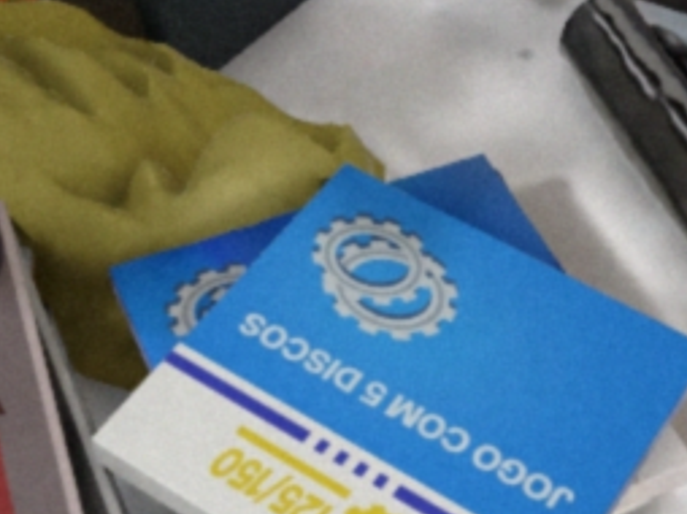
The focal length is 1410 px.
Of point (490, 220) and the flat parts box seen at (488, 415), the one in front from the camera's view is the flat parts box seen at (488, 415).
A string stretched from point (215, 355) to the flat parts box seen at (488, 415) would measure 79 mm.
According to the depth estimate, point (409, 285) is 417 mm from the camera.
